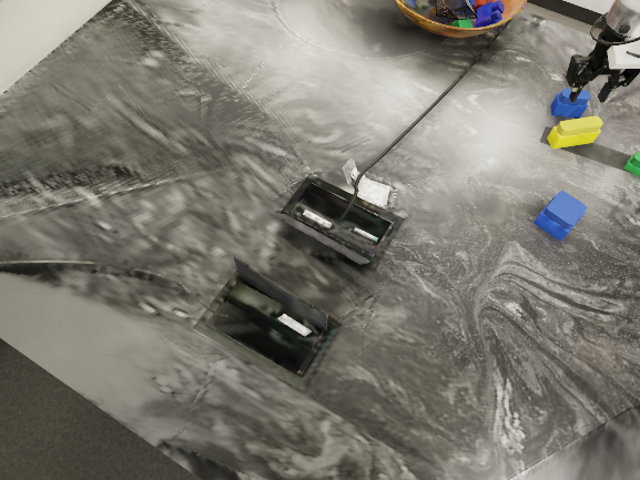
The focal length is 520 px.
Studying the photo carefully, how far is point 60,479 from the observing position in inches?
66.48

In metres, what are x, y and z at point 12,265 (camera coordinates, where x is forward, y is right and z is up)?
(0.977, -0.583, -0.048)

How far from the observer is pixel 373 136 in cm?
114.2

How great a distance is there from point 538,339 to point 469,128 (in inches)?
19.21

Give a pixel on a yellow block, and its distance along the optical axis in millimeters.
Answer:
(565,130), 1087 millimeters

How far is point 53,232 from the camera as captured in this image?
3.325 feet

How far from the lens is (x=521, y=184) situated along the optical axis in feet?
3.570

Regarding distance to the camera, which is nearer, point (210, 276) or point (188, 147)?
point (210, 276)

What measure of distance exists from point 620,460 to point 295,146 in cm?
82.5

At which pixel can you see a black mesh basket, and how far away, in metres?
(447,12), 1.232 metres

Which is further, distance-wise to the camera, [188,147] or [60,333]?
[188,147]

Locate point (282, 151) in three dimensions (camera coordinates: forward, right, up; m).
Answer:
(1.119, -0.081, 0.191)

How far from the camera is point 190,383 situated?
880 mm

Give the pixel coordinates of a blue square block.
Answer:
(569,214)

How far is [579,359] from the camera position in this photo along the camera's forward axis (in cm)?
91.3

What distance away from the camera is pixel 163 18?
1.314 metres

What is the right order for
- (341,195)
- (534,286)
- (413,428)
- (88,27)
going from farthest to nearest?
(88,27)
(341,195)
(534,286)
(413,428)

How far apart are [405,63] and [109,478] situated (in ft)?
5.149

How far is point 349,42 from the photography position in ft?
4.203

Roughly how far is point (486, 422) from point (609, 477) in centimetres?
20.0
